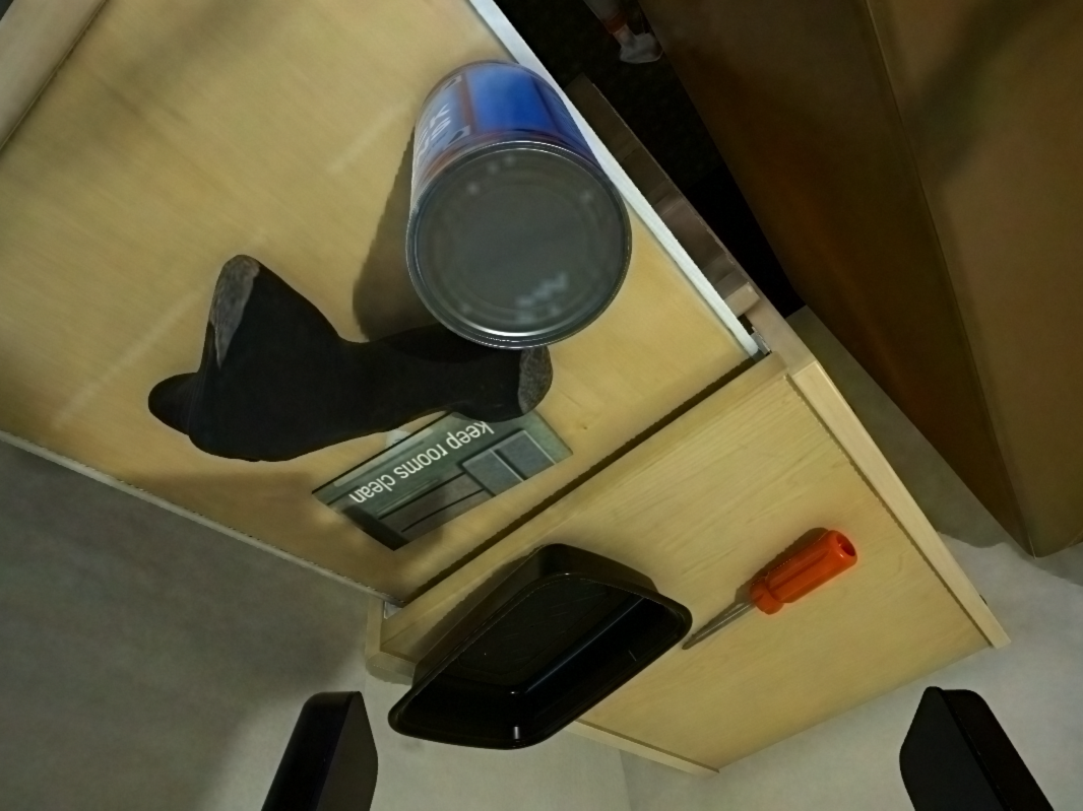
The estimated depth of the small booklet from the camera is 40.8 cm.
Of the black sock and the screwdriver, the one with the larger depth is the screwdriver.
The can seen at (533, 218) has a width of 7.0 cm.
